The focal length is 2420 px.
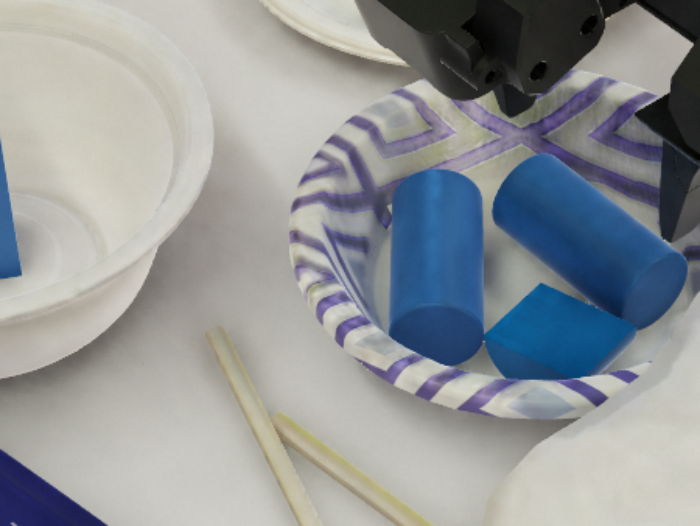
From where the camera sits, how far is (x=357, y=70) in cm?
85.3

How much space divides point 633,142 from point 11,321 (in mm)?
214

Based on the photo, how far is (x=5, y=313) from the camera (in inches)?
27.10

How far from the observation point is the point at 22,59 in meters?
0.798

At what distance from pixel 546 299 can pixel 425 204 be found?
0.160 feet

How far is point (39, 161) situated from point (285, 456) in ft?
0.507

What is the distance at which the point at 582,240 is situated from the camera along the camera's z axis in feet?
2.464

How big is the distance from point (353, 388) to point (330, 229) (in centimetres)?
5.0

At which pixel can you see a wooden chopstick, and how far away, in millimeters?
(235, 380), 744 millimeters

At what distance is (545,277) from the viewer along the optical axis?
777 mm

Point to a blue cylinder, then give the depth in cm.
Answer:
[610,277], 74.3 cm

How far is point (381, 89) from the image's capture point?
846 mm

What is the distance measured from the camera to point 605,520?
2.177 feet

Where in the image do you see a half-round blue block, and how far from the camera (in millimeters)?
[521,352], 730 millimeters

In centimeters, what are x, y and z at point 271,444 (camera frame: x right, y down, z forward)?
(-2.4, 5.4, 72.6)

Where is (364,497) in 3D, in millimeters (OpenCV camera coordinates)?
(4, 69, 713)

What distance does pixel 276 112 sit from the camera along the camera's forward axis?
838mm

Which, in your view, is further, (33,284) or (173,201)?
(33,284)

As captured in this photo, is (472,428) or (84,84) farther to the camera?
(84,84)
